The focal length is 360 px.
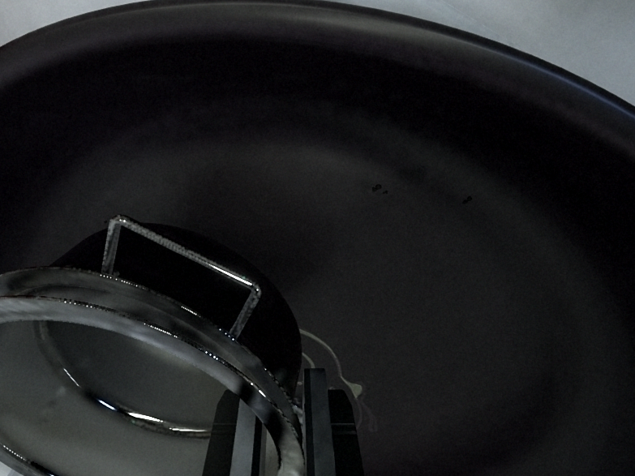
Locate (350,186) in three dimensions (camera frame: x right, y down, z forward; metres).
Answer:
(0.011, -0.018, 0.128)

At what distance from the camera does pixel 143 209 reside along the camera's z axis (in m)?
0.147

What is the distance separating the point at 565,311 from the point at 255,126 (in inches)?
5.13

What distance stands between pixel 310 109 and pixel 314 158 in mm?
18

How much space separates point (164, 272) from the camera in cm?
8.6

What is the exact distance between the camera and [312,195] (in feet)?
0.432

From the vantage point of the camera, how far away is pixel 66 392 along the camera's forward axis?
12.2 centimetres

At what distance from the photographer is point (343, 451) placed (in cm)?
8.6

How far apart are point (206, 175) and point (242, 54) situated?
6.4 centimetres

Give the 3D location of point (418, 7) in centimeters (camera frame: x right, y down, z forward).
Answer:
(2.2, -5.1, 8.3)

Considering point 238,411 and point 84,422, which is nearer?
point 238,411

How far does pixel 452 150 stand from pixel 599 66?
4.5 centimetres

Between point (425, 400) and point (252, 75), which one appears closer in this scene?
point (252, 75)

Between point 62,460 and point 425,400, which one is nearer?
point 62,460

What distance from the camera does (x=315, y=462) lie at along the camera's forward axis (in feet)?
0.260

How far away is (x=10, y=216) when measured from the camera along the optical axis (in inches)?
5.33

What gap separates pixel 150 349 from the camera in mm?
115
